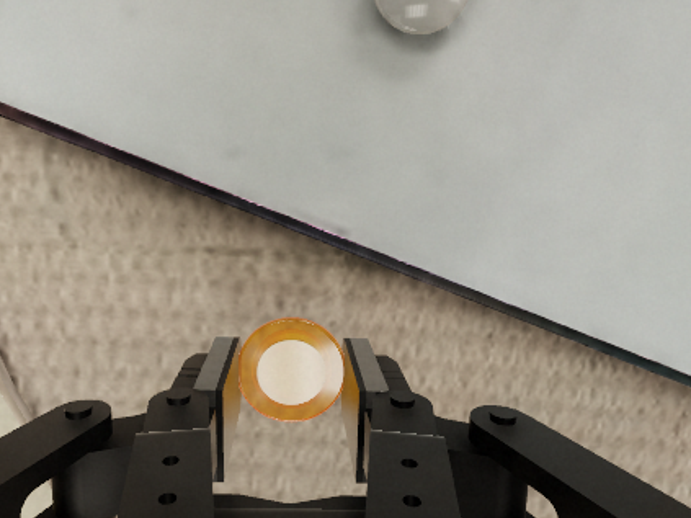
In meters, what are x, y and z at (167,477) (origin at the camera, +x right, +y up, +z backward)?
(-0.025, -0.031, -0.076)

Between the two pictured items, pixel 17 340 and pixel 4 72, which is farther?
pixel 17 340

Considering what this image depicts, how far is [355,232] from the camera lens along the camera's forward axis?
0.603 feet

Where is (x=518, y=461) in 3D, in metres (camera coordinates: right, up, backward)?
(0.029, -0.035, -0.099)

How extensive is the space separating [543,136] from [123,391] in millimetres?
167

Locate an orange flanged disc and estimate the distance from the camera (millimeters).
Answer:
(280,358), 150 millimeters

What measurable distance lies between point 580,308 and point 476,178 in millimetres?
58

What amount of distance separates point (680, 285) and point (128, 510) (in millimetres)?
192

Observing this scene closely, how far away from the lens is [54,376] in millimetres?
188

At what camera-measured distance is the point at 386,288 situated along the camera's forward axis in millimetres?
194

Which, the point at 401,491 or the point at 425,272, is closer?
the point at 401,491

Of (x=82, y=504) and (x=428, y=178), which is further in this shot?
(x=428, y=178)

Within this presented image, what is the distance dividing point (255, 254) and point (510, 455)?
11.0 centimetres

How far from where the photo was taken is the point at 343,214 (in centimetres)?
18.2

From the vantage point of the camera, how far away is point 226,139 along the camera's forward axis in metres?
0.17

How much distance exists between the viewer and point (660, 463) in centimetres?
21.8

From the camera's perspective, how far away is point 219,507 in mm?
82

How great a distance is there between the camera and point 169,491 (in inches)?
2.90
